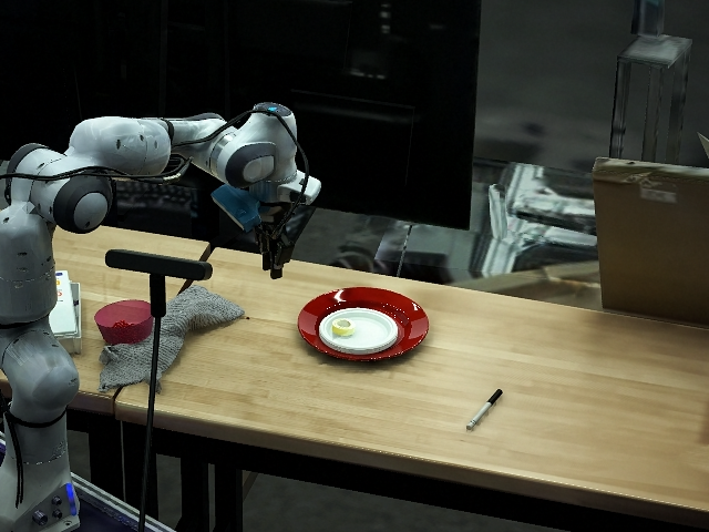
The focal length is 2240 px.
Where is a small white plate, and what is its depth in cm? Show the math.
Pixel: (371, 323)
Edges: (319, 331), (397, 331)
Apparent span = 397 − 319 = 78 px
Real span ≈ 15.5 cm
Distance = focal length × real span ÷ apparent span = 2240 × 15.5 ÷ 78 = 445.1 cm
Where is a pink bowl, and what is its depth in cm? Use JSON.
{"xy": [144, 324], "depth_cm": 437.9}
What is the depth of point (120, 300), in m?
4.55
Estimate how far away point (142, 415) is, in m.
4.25
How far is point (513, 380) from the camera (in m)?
4.33
